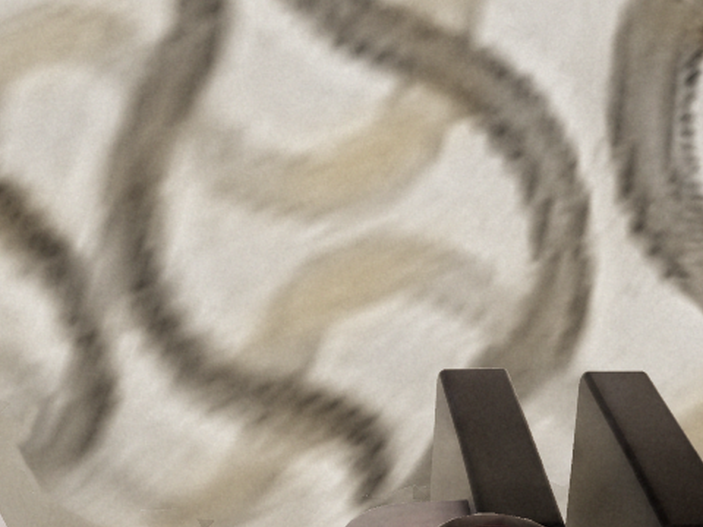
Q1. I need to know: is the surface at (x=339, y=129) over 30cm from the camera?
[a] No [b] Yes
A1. b

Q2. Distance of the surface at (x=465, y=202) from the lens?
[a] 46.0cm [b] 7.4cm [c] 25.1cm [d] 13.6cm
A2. a

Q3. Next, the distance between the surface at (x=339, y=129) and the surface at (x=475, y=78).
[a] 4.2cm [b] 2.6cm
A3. a

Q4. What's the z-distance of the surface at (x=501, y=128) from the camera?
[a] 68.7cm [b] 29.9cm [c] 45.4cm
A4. c

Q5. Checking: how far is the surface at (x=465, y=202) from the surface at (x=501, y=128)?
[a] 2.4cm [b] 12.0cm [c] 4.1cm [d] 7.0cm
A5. a

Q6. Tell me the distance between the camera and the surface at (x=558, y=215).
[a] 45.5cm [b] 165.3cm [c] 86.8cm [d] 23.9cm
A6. a

